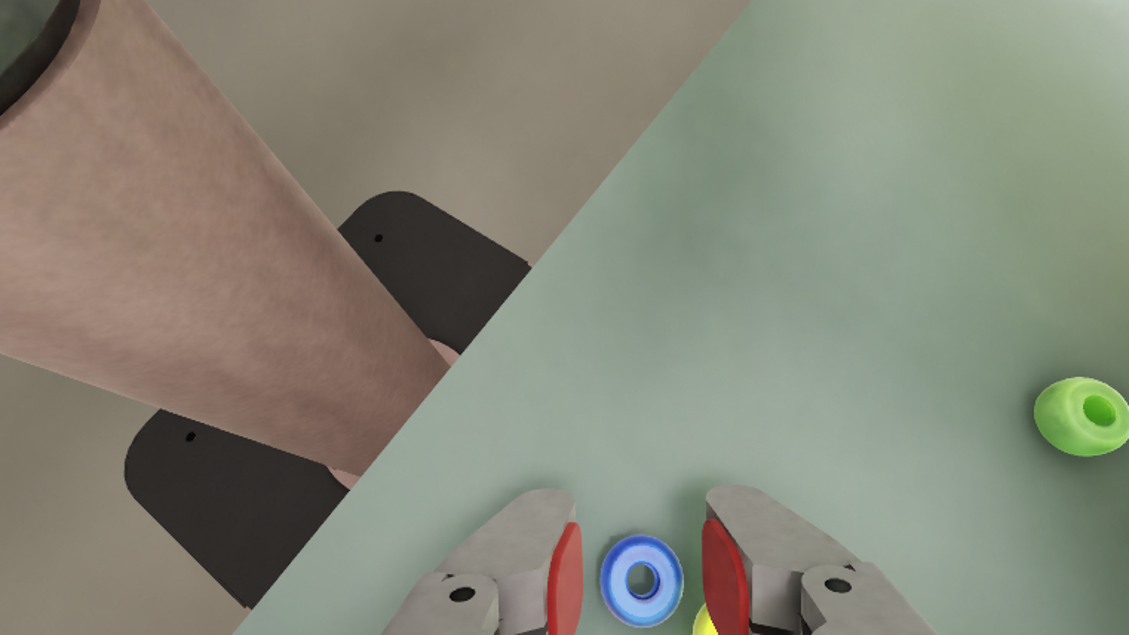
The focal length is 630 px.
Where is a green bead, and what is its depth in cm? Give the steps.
Position in the image: (1107, 426)
Endpoints: (1083, 378), (1083, 455)
Size in pixels = 455 - 378 = 77 px
True size ≈ 2.8 cm
Distance = focal length × true size / size in pixels = 630 × 2.8 / 77 = 22.9 cm
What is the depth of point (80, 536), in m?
0.919
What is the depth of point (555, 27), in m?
1.340
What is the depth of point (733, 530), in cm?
17.2
